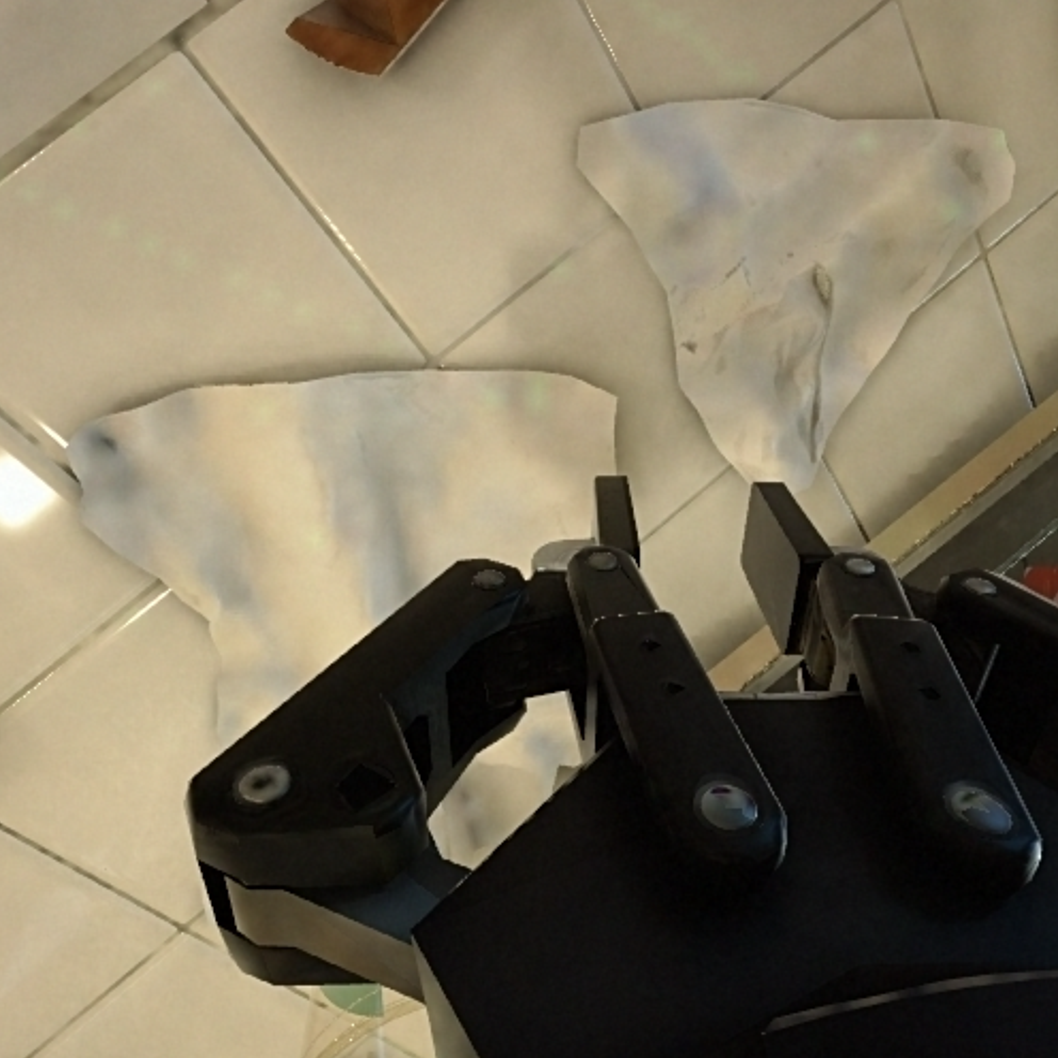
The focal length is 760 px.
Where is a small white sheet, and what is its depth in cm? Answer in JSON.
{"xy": [756, 195], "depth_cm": 28.0}
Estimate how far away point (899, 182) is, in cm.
29.1
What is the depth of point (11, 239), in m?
0.216
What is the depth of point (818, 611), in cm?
13.3
